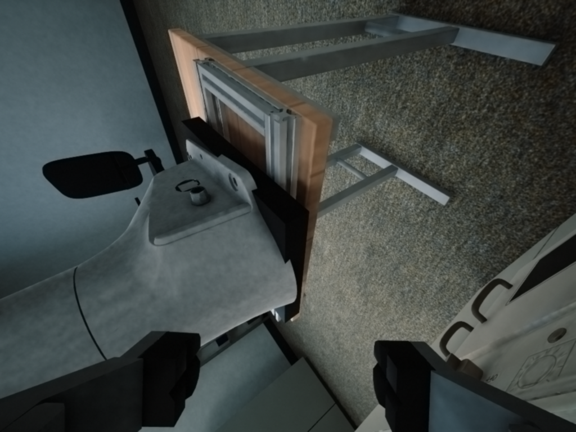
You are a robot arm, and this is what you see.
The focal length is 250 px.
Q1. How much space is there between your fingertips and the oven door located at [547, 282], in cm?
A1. 29.9

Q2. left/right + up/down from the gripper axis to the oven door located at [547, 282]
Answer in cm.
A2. 24.9 right and 2.1 down

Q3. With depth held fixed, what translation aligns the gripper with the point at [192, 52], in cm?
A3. 12.0 left and 24.1 up

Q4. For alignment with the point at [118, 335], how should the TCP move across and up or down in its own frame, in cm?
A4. 11.3 left and 3.4 down

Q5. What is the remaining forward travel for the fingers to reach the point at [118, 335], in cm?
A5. 8.0

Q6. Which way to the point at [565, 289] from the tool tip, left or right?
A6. right

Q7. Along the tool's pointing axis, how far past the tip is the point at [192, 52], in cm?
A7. 22.0

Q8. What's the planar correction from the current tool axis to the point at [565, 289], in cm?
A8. 21.7 right and 1.4 down

